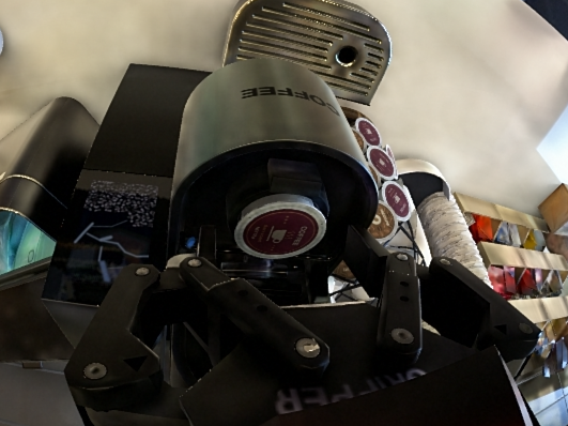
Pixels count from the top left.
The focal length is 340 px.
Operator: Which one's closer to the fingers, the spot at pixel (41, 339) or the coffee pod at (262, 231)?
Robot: the coffee pod at (262, 231)
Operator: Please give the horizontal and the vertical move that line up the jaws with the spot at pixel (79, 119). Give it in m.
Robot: left: 0.222 m; up: 0.050 m
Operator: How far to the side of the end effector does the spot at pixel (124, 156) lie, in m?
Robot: left: 0.112 m
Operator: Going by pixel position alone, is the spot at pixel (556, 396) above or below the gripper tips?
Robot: below
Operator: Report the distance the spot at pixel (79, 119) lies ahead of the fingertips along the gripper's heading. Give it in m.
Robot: approx. 0.300 m
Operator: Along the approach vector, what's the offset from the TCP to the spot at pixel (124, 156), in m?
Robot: approx. 0.130 m
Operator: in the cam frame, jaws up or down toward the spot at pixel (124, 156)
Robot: up
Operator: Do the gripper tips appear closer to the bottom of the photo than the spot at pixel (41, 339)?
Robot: no
